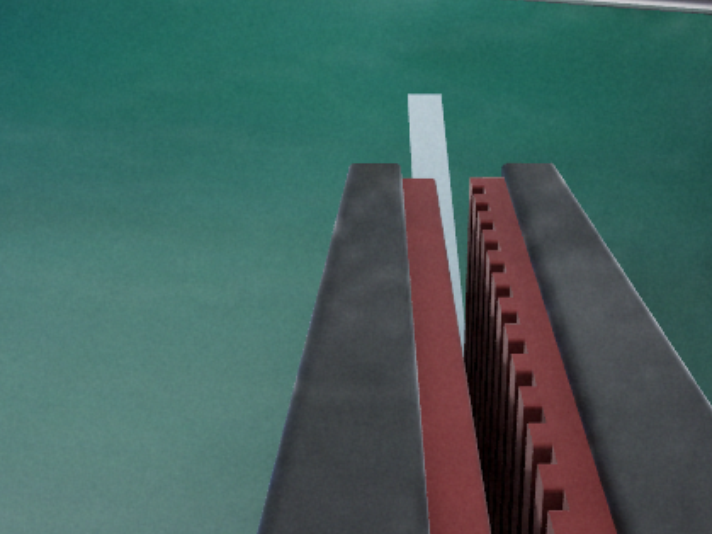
Could you estimate how far point x=624, y=327 is from the camera?
Maybe 7.5 centimeters.
Along the viewing direction, how far away is point x=22, y=73?
The camera is 20.7 centimeters from point x=22, y=73.
Depth reading at point x=99, y=313?
15.7 centimeters from the camera.
How far from the camera would you say point x=469, y=512 is?
It's about 5.9 centimeters away.
distance from point x=469, y=512 to point x=99, y=313?
approx 10.6 centimeters
